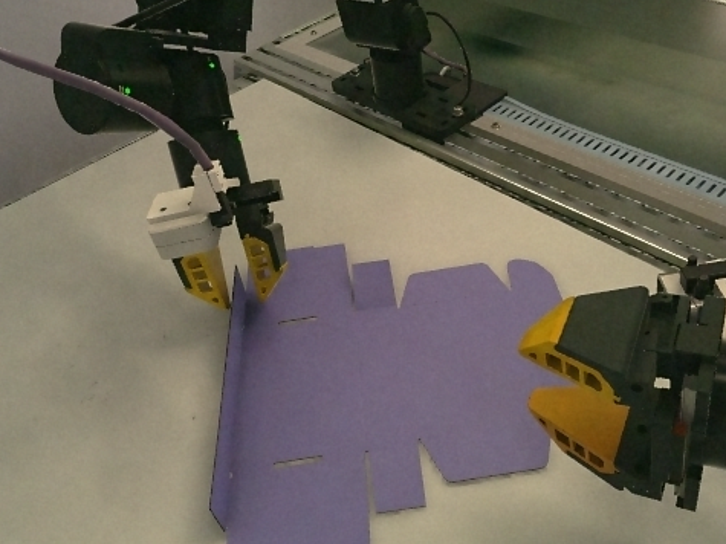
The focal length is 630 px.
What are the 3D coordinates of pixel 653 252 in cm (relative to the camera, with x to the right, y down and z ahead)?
(27.4, -1.8, 58.0)

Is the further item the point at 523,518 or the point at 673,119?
the point at 673,119

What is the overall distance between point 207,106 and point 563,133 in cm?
42.2

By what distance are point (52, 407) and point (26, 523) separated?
0.103 metres

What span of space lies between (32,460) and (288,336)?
0.219 metres

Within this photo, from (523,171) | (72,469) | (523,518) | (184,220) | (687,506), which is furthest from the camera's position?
(523,171)

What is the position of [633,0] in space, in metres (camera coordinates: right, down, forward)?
(0.415, -0.415, 0.959)

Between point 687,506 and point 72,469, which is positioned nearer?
point 687,506

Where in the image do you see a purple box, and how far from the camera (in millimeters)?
(269, 515), 440 millimeters

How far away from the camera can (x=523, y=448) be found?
44.6cm

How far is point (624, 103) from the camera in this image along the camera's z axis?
2.489ft

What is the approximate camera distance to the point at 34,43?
80.1 cm

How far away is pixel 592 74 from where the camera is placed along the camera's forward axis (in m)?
0.818

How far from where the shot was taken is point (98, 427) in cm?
52.2

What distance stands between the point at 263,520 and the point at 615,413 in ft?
0.812

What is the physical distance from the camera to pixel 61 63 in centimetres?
44.9

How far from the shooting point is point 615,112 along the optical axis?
2.451 ft

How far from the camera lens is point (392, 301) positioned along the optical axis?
570 mm
